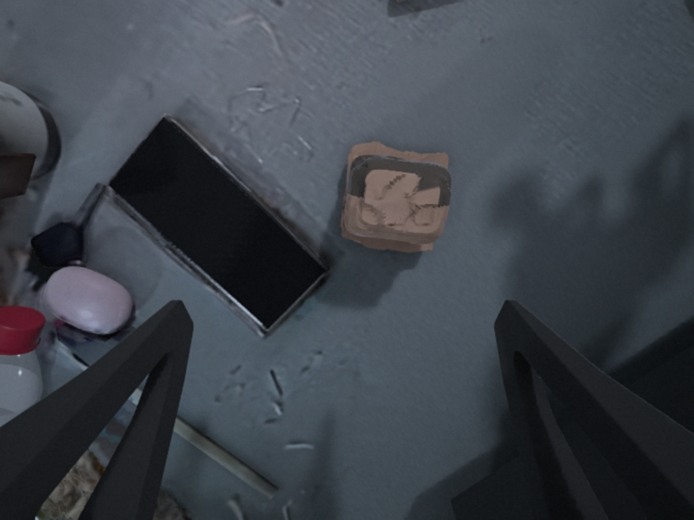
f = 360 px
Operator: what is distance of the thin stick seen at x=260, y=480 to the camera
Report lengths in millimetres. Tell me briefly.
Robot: The depth of the thin stick seen at x=260, y=480 is 321mm.
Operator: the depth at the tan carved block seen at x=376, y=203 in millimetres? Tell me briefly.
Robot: From the lens, the tan carved block seen at x=376, y=203 is about 191mm away.
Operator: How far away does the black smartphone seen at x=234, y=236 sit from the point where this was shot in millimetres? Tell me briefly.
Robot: Relative to the camera, the black smartphone seen at x=234, y=236 sits at a depth of 275mm.
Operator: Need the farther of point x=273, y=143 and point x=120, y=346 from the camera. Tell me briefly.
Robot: Out of point x=273, y=143 and point x=120, y=346, the one further from the camera is point x=273, y=143.
